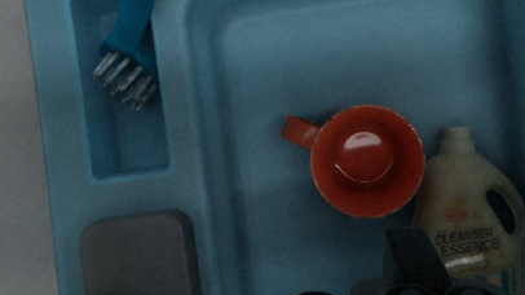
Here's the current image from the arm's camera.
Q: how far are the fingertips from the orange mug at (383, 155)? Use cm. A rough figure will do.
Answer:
17 centimeters in a straight line.
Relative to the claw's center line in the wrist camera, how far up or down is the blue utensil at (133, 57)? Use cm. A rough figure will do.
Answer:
Around 4 centimeters up, I think.
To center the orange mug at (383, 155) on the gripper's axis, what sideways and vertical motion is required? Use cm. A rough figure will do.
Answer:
The sideways and vertical offset from the gripper's axis to the orange mug at (383, 155) is 2 centimeters right and 2 centimeters down.
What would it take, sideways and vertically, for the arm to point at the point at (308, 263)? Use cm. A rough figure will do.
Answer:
Go 2 centimeters left and 8 centimeters down.
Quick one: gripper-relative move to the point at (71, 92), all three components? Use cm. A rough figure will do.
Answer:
The fingertips need to go 14 centimeters left, 2 centimeters up and 13 centimeters forward.
